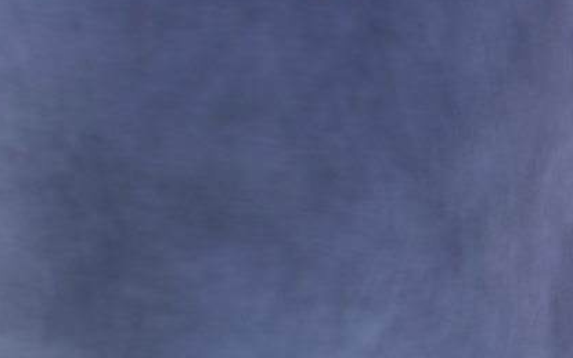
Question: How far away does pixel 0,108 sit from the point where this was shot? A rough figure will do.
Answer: Its depth is about 11 cm.

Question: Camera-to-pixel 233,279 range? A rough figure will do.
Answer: That's 11 cm.

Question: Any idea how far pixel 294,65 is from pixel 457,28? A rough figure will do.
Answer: Around 1 cm.

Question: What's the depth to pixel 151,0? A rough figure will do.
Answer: It's about 11 cm away.

